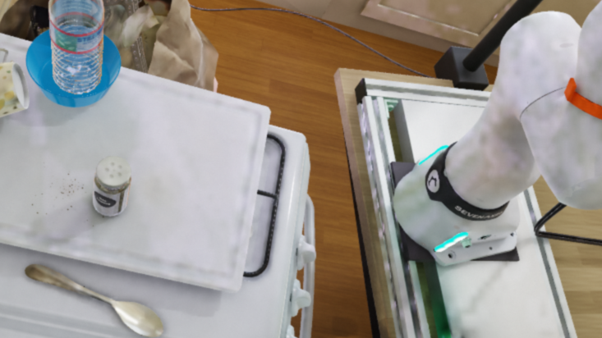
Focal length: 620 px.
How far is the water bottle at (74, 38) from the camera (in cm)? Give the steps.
Actual size ≈ 6.1 cm
Edge pixels: (51, 38), (103, 38)
Apparent size = 103 − 51 = 52 px
Depth = focal length × actual size ÷ apparent size = 620 × 6.1 ÷ 52 = 72.7 cm
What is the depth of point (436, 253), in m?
0.975
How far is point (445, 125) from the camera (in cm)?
113.1
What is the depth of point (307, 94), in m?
2.197
